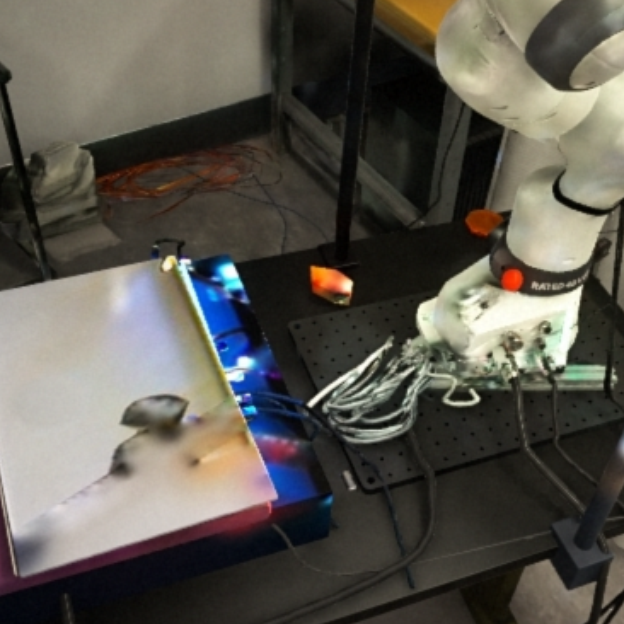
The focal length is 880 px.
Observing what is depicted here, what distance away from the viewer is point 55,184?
8.414 feet

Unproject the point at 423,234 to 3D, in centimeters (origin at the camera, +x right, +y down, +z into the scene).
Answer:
(18.2, -12.6, 143.5)

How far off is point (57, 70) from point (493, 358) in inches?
74.60

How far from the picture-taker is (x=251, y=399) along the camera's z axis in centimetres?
103.1

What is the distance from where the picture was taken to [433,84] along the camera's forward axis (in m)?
2.556

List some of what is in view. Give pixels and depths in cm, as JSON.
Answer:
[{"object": "coiled grey cable", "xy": [384, 384], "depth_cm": 113.5}, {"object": "dark cable", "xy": [544, 473], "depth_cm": 104.2}, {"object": "white rectangular slab", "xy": [118, 389], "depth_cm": 98.9}]

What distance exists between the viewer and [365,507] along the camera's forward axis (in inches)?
41.42

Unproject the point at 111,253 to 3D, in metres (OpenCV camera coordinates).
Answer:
(-0.590, -0.172, 2.656)

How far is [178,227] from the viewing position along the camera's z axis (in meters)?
2.754

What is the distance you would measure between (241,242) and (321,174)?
17.50 inches

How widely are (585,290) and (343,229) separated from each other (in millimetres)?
381

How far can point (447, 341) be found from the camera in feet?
3.801

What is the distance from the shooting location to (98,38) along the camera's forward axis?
2605 mm

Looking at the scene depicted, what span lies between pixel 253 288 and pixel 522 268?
1.382ft

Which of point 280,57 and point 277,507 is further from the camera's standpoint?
point 280,57

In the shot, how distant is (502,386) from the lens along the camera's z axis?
1173 millimetres

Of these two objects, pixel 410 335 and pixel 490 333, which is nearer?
pixel 490 333

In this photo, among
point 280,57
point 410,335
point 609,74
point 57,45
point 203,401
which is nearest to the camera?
point 609,74
